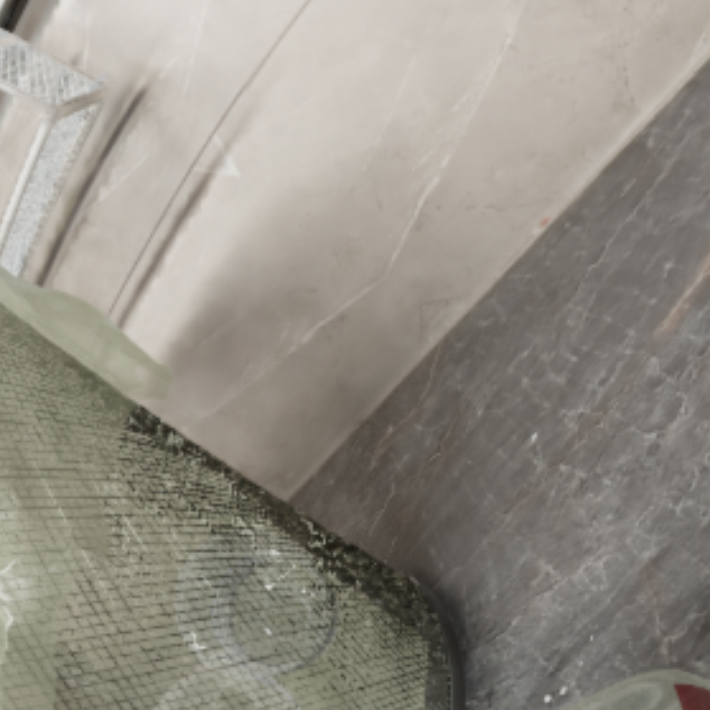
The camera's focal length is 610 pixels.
- straight-line distance the mesh bin at <388, 586> to point <563, 637>: 8 centimeters
- straight-line distance point <619, 622> to point <204, 332>: 40 centimeters
- straight-line distance point <645, 215> to point <321, 344>: 27 centimeters
- straight-line distance point <469, 594> to point <571, 118>: 32 centimeters
- point <571, 118> depth: 39 centimeters
- the mesh bin at <388, 586> distance to camera: 26 centimeters
- point <321, 344> camera range: 50 centimeters
